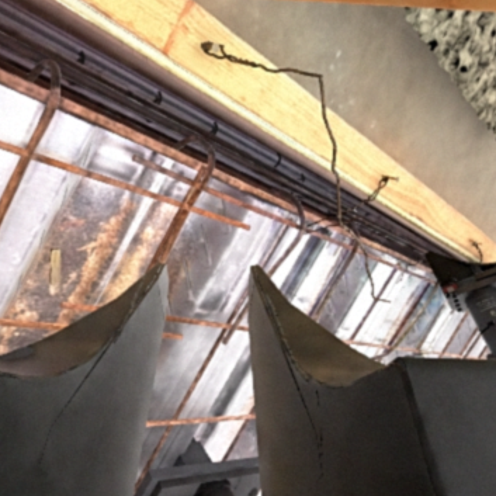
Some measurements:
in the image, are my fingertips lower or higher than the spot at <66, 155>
lower
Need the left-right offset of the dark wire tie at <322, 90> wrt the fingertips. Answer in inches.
2 inches to the right
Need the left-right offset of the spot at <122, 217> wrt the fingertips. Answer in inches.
4 inches to the left
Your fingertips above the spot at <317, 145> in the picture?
no
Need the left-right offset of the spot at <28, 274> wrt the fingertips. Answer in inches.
8 inches to the left
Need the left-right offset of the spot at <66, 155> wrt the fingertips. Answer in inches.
5 inches to the left
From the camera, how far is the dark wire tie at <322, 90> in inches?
9 inches
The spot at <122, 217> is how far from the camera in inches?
19 inches
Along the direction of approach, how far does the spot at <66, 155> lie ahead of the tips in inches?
7 inches
